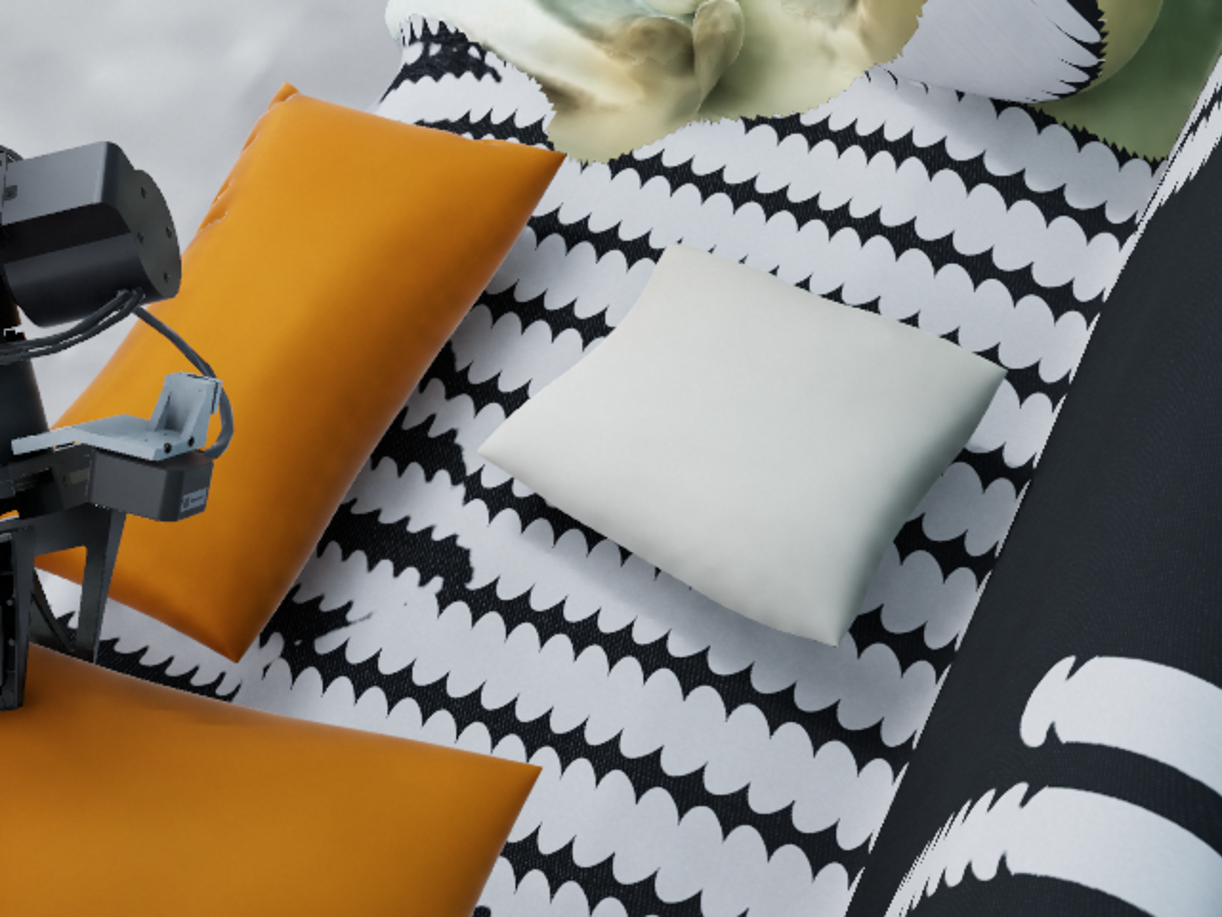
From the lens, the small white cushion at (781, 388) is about 146cm away.
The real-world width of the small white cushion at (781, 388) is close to 21cm.
